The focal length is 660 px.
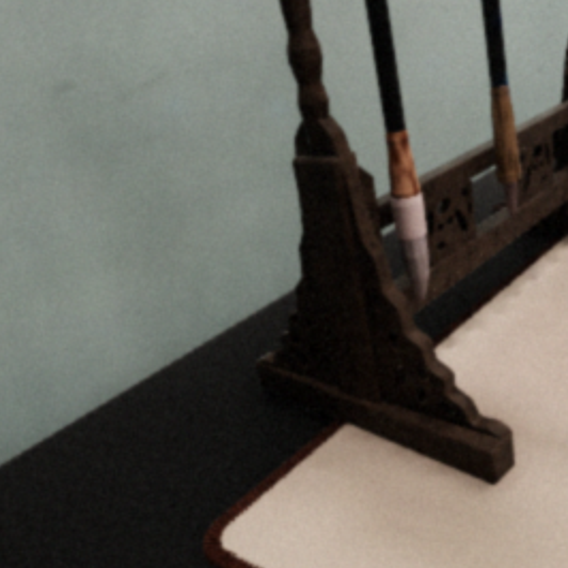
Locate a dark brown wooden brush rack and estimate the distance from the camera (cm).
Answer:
[391,398], 28.3 cm

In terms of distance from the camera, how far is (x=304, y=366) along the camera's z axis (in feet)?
1.05

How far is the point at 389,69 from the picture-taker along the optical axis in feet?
0.84

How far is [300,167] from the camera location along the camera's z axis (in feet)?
0.86

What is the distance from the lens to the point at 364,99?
0.56m

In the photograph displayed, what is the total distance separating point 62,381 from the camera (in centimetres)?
40.4

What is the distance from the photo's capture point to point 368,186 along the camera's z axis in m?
0.27

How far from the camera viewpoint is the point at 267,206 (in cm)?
50.1

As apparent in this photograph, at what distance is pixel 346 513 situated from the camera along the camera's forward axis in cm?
25.3
